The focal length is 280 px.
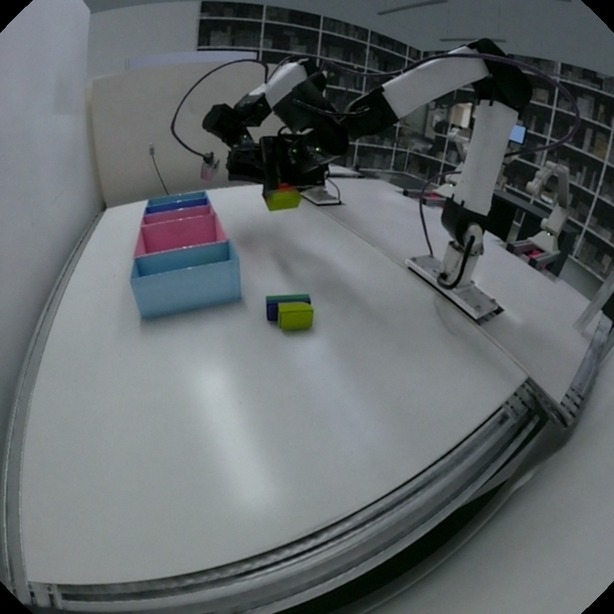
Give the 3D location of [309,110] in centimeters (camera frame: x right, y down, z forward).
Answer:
(0.4, -27.1, 32.7)

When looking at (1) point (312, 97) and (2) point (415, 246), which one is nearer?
(1) point (312, 97)

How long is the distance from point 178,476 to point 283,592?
15.8 cm

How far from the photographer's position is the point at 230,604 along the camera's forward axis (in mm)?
150

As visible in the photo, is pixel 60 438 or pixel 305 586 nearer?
pixel 305 586

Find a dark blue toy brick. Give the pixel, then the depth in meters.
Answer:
(270, 305), 0.396 meters

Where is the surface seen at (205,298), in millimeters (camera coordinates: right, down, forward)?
(-157, -13, 421)

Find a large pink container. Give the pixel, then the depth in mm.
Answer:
(190,226), 552 mm

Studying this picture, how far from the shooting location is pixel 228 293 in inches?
17.07

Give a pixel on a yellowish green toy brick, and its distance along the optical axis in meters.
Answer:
(285,202), 0.527 meters

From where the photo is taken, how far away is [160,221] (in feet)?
1.90

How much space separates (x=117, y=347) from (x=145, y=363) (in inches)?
2.46

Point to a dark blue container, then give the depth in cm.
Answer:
[187,205], 65.4 cm

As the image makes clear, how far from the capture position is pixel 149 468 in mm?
220

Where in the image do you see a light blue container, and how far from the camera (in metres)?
(183, 276), 0.382 metres

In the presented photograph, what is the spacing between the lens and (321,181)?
18.93 inches

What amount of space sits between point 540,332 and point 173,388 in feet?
2.14

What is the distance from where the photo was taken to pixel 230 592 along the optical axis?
14.6 cm

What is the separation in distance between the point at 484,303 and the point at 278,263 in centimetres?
40.9

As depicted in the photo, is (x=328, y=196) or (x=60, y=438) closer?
(x=60, y=438)

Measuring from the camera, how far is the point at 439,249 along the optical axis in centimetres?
69.1

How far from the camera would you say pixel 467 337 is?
415 mm

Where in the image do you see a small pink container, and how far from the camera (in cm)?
(165,215), 57.7 cm
